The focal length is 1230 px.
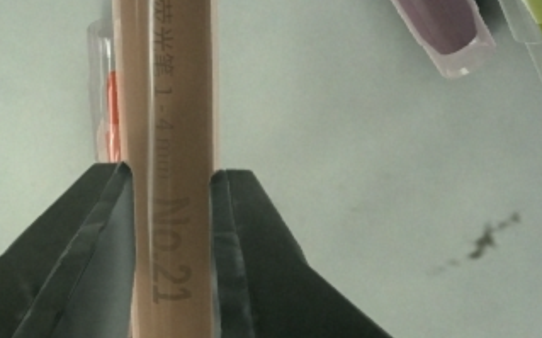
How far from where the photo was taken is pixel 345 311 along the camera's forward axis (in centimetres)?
9.7

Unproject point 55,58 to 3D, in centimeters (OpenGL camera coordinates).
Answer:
(-4.0, 2.1, -22.8)

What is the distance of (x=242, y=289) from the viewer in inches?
4.03

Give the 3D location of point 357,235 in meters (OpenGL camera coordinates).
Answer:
(0.017, -0.013, -0.236)

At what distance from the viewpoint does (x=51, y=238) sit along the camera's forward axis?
0.373 ft

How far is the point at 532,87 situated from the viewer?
212mm

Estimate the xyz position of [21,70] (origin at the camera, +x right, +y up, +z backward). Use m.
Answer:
(-0.047, 0.019, -0.231)

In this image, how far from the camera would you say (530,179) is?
0.222m

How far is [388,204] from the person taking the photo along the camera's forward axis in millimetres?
231

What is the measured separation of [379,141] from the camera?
0.224 m

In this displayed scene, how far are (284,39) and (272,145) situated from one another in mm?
22

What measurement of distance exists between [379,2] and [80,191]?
9.2cm

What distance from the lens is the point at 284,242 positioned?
0.381 ft

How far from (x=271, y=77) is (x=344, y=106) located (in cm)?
1.4

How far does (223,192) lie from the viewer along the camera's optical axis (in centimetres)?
13.4

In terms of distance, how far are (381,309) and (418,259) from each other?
1.5 cm
